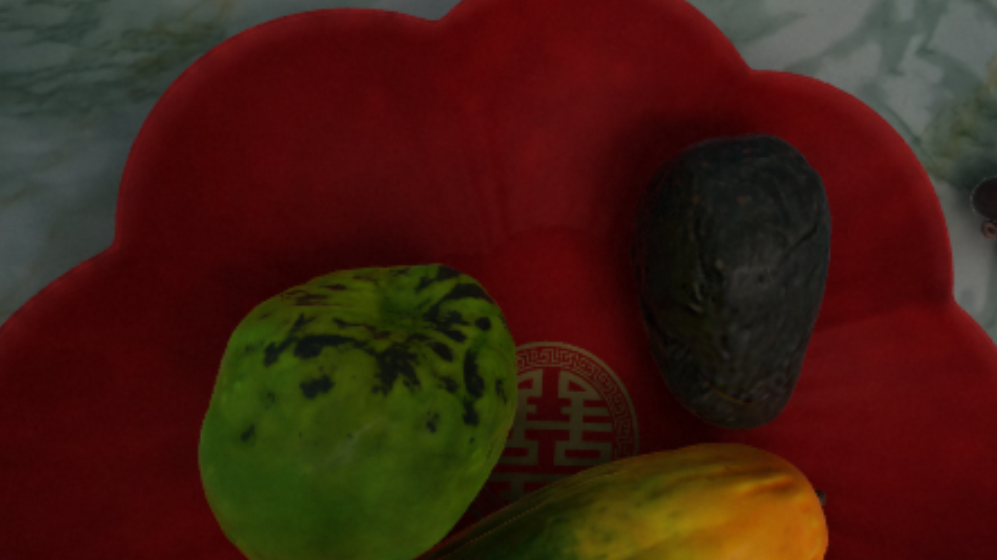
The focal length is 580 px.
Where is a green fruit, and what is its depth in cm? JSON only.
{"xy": [361, 367], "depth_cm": 10.2}
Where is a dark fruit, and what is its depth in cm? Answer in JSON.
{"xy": [719, 284], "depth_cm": 14.2}
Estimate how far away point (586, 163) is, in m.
0.187
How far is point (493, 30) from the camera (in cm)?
15.8
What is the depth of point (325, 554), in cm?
10.6
